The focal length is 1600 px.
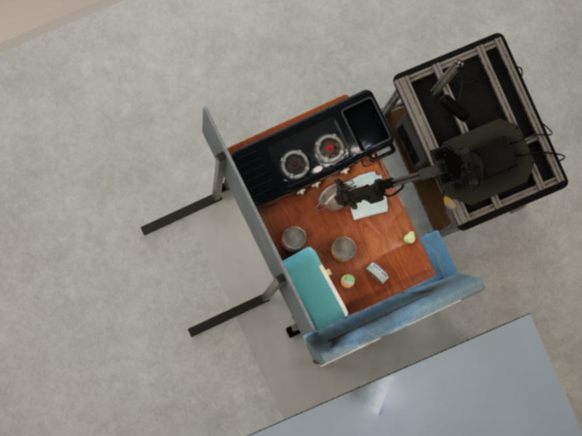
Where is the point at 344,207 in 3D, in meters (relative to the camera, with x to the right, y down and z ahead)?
(0.156, -0.030, 4.626)

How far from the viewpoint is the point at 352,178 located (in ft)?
15.21

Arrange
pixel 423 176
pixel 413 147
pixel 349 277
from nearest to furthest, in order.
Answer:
1. pixel 423 176
2. pixel 349 277
3. pixel 413 147

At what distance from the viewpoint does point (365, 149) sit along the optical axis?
4.60 meters

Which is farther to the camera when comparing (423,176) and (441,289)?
(441,289)

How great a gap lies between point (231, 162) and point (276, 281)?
0.35 metres

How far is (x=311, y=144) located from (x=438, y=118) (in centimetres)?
39.0

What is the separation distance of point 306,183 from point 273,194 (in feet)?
0.33

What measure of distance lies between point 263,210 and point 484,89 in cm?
74.6

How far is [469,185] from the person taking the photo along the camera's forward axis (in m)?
4.49

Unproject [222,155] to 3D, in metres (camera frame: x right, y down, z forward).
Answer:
(-0.187, -0.171, 4.348)

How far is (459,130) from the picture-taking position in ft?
15.35

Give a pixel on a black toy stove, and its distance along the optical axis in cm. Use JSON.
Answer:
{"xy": [328, 153], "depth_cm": 459.5}

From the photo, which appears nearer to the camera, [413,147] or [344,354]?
[344,354]

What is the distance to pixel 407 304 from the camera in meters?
4.64

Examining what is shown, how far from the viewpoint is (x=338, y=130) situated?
460.7 cm

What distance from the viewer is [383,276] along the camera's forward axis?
455.2cm

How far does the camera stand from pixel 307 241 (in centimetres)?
460.9
